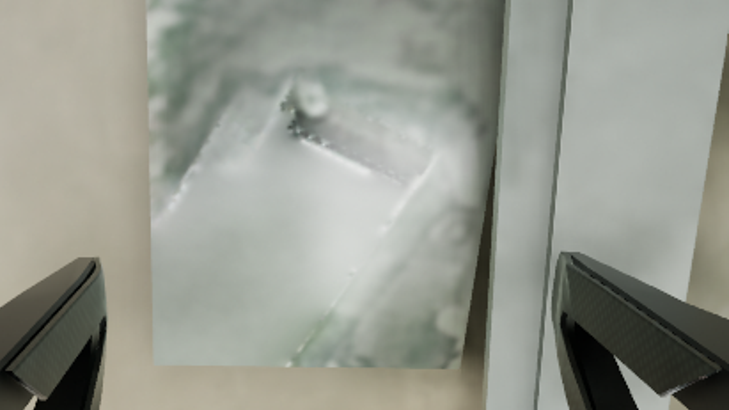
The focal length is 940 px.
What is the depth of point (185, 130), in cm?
19.8
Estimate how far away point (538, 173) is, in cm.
19.2
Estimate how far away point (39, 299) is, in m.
0.142
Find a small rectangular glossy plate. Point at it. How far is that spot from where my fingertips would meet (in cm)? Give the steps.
Where the fingertips would meet: pixel (333, 294), depth ≈ 17.4 cm
Small rectangular glossy plate: pixel (350, 125), depth ≈ 19.9 cm
Ahead = object depth − fingertip depth = 19.9 − 17.4 = 2.5 cm
Right of the fingertips ≈ 0.5 cm
Down from the fingertips ≈ -3.0 cm
Total distance = √(ahead² + right² + down²) = √(2.5² + 0.5² + (-3.0)²) = 3.9 cm
